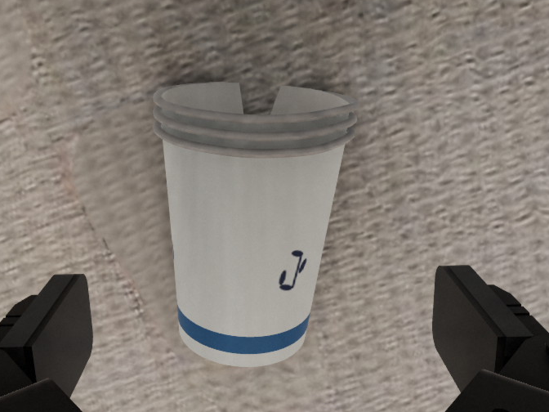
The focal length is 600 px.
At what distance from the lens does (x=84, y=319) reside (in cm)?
14.2

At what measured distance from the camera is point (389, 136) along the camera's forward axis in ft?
0.849

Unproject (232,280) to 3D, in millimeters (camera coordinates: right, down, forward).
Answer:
(-15, 26, 210)

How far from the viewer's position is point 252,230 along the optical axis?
0.201m

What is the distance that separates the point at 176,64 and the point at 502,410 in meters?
0.198

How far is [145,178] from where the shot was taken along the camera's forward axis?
259 mm

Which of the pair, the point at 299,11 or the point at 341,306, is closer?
the point at 299,11

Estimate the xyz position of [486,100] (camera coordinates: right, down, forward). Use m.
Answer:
(0.090, -0.045, 0.257)

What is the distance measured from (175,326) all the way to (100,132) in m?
0.097

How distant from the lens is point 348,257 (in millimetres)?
273

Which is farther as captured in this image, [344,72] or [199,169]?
[344,72]

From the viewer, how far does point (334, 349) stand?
0.285m

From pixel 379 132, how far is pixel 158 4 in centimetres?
10.7

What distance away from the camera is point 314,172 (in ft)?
0.674

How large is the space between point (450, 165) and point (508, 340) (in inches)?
6.37

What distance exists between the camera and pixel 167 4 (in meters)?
0.239

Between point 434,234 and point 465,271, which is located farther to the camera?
point 434,234

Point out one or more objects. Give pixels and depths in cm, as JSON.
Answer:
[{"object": "white paper cup", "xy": [264, 279], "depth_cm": 21.1}]
